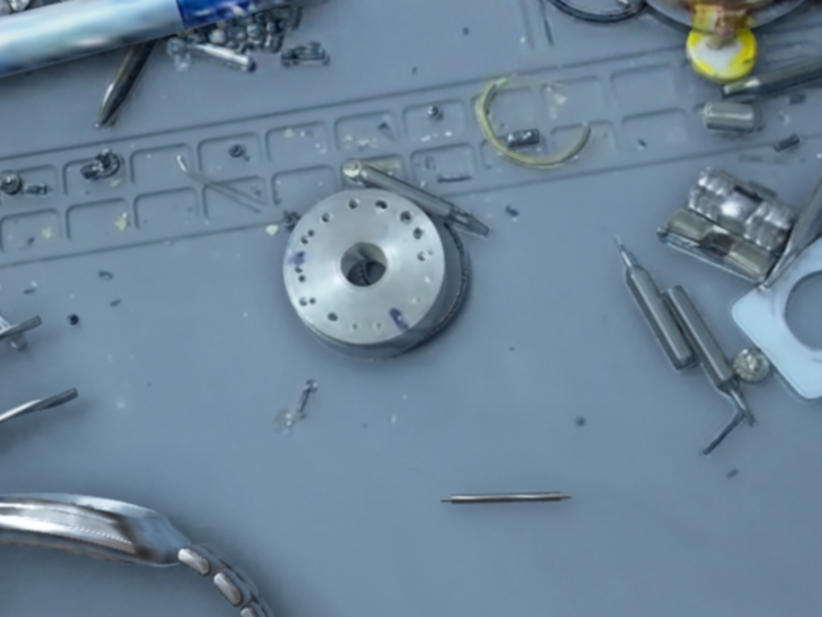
Estimate the silver round staking block's real width, not how big it looks in the image. Report lengths in centimetres. Just the number.

3.2

What distance is the silver round staking block from the camera at in centimetres? Just the number.

26.9

